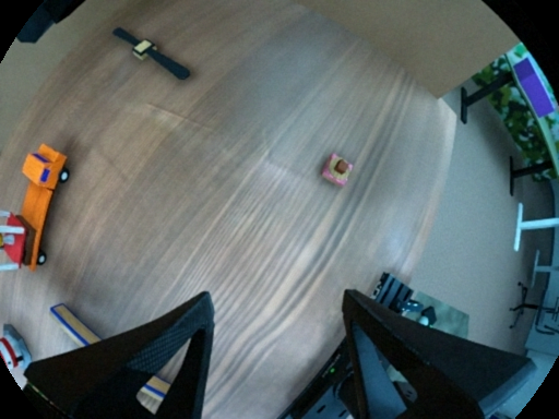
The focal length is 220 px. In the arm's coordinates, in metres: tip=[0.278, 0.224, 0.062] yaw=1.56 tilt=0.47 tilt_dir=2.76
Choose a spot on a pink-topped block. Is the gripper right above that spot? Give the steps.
Pink-topped block: pixel (335, 169)
Where the gripper would land: (255, 261)
Gap right in the picture ≈ 0.098 m
Gap up in the picture ≈ 0.106 m
Picture right, in the arm's axes = (cos(yaw), sin(yaw)) = (cos(1.56), sin(1.56)) = (0.011, 1.000)
Picture up, in the arm's axes = (-sin(yaw), cos(yaw)) = (-1.000, 0.011)
Move = gap right * picture right + gap up * picture up = 0.098 * (0.011, 1.000) + 0.106 * (-1.000, 0.011) = (-0.105, 0.099) m
Target = tip + move = (0.278, 0.224) + (-0.105, 0.099) = (0.173, 0.323) m
Length of the move = sqrt((-0.105)^2 + 0.099^2) = 0.144 m
Lined up (within 0.02 m)? 0.144 >= 0.02, so no
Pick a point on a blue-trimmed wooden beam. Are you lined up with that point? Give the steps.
Blue-trimmed wooden beam: pixel (67, 318)
Where the gripper would land: (255, 261)
Gap right in the picture ≈ -0.277 m
Gap up in the picture ≈ -0.090 m
Picture right, in the arm's axes = (cos(yaw), sin(yaw)) = (cos(1.56), sin(1.56)) = (0.011, 1.000)
Picture up, in the arm's axes = (-sin(yaw), cos(yaw)) = (-1.000, 0.011)
Move = gap right * picture right + gap up * picture up = -0.277 * (0.011, 1.000) + (-0.090) * (-1.000, 0.011) = (0.087, -0.278) m
Target = tip + move = (0.278, 0.224) + (0.087, -0.278) = (0.365, -0.054) m
Length of the move = sqrt(0.087^2 + (-0.278)^2) = 0.291 m
Lined up (within 0.02 m)? 0.291 >= 0.02, so no
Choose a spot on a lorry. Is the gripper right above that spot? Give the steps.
Lorry: pixel (40, 189)
Where the gripper would land: (255, 261)
Gap right in the picture ≈ -0.315 m
Gap up in the picture ≈ 0.090 m
Picture right, in the arm's axes = (cos(yaw), sin(yaw)) = (cos(1.56), sin(1.56)) = (0.011, 1.000)
Picture up, in the arm's axes = (-sin(yaw), cos(yaw)) = (-1.000, 0.011)
Move = gap right * picture right + gap up * picture up = -0.315 * (0.011, 1.000) + 0.090 * (-1.000, 0.011) = (-0.093, -0.314) m
Target = tip + move = (0.278, 0.224) + (-0.093, -0.314) = (0.185, -0.090) m
Length of the move = sqrt((-0.093)^2 + (-0.314)^2) = 0.327 m
Lined up (within 0.02 m)? 0.327 >= 0.02, so no
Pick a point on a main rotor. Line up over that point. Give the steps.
Main rotor: pixel (175, 68)
Where the gripper would land: (255, 261)
Gap right in the picture ≈ -0.117 m
Gap up in the picture ≈ 0.265 m
Picture right, in the arm's axes = (cos(yaw), sin(yaw)) = (cos(1.56), sin(1.56)) = (0.011, 1.000)
Picture up, in the arm's axes = (-sin(yaw), cos(yaw)) = (-1.000, 0.011)
Move = gap right * picture right + gap up * picture up = -0.117 * (0.011, 1.000) + 0.265 * (-1.000, 0.011) = (-0.266, -0.114) m
Target = tip + move = (0.278, 0.224) + (-0.266, -0.114) = (0.012, 0.110) m
Length of the move = sqrt((-0.266)^2 + (-0.114)^2) = 0.289 m
Lined up to begin with (within 0.02 m)? 0.289 >= 0.02, so no
